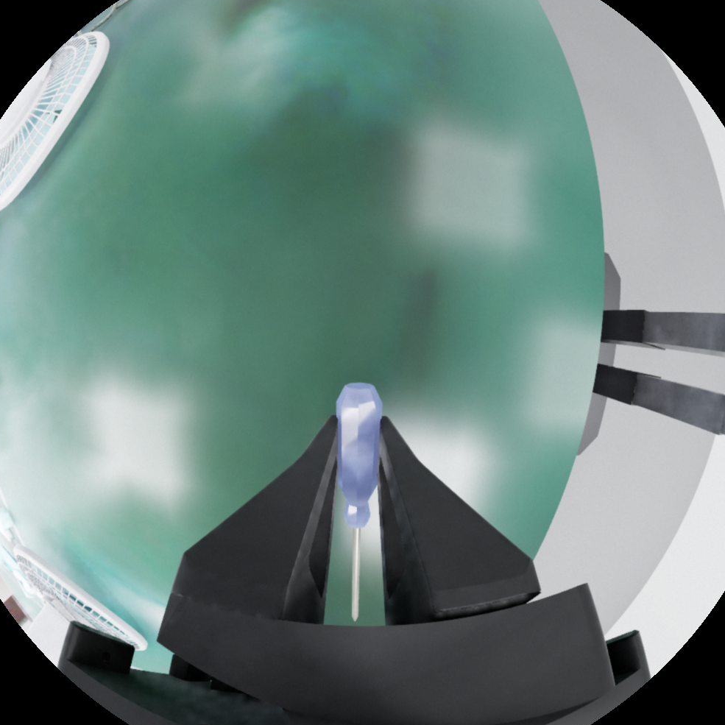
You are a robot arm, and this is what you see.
Question: Is the purple handled screwdriver at (354,461) farther from the camera than the spot at (411,609)? Write 1 for yes and 0 for no.
Answer: 1

Question: The spot at (577,503) further away than the spot at (409,460)? Write 1 for yes and 0 for no.
Answer: 1

Question: Checking: how far is the spot at (409,460) from the purple handled screwdriver at (354,461), in inches?
Answer: That's roughly 1.2 in.

Question: Okay, the spot at (419,534) versus the spot at (683,394): which one's closer to the camera?
Answer: The spot at (419,534) is closer.

Question: How far are the spot at (659,327) and the spot at (635,233) from each other, in inches?
Answer: About 43.8 in apart.

Question: How far apart, point to point, are the spot at (577,503) and the spot at (411,609), in inches?
Answer: Around 58.0 in, point to point.

Question: Which is closest to the camera between the spot at (659,327) and the spot at (635,233)?
Answer: The spot at (659,327) is the nearer one.

